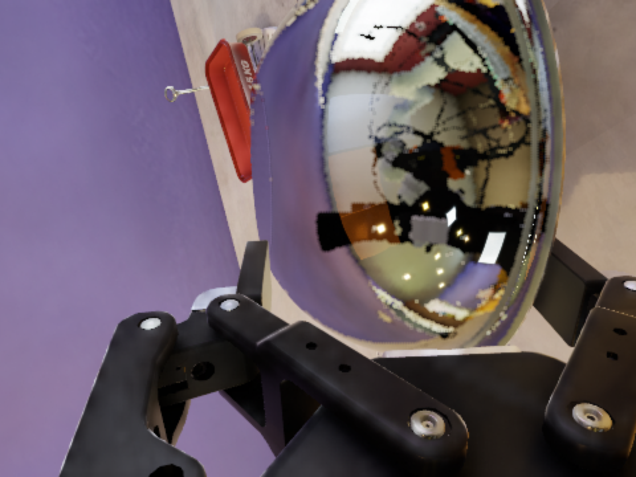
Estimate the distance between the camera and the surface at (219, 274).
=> 542 mm.
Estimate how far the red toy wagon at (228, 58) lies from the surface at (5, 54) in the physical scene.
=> 246 mm.
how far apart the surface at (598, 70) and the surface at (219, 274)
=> 434 mm.
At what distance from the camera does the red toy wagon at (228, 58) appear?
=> 358 mm.
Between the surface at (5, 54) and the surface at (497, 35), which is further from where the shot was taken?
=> The surface at (5, 54).
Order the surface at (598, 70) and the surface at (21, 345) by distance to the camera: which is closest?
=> The surface at (598, 70).
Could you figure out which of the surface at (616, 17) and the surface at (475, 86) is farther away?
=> The surface at (616, 17).
